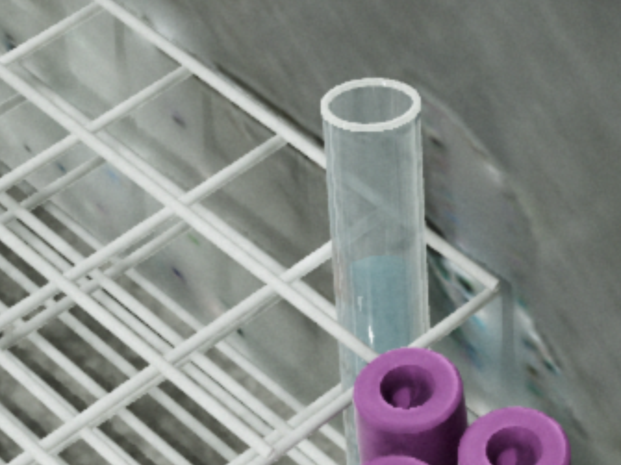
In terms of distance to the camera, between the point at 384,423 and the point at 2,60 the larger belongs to the point at 2,60.
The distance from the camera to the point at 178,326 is 464 mm.
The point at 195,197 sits 383 mm from the camera.
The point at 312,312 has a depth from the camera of 363 mm.
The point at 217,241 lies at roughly 375 mm from the camera.
